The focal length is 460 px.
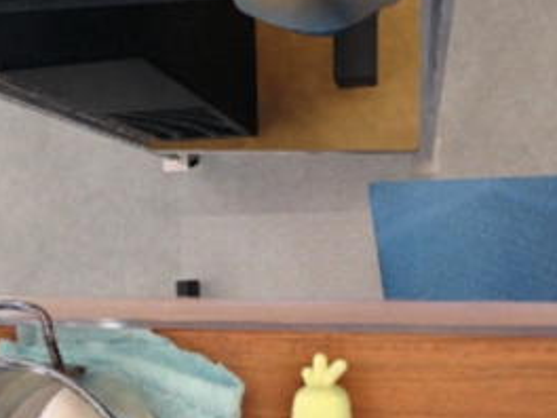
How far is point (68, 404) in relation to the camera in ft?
0.501

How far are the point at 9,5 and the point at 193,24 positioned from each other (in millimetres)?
304

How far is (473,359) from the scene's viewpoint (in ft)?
0.467

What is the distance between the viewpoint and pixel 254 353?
0.543 ft

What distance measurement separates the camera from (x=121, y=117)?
0.634m

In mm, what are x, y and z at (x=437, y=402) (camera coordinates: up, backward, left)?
(-66, -144, -55)

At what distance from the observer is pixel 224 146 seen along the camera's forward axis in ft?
2.448

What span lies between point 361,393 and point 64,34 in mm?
440

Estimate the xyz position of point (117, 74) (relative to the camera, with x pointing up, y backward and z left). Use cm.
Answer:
(12.2, -49.3, 15.1)

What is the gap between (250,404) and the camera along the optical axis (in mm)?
164

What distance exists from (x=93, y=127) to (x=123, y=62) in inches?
8.97

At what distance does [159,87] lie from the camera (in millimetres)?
525

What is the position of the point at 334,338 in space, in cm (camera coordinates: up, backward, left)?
(-4.7, -15.7, -2.0)

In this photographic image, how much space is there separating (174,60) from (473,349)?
43.4 cm

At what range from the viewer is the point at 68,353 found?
7.17 inches

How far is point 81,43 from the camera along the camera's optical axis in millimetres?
464
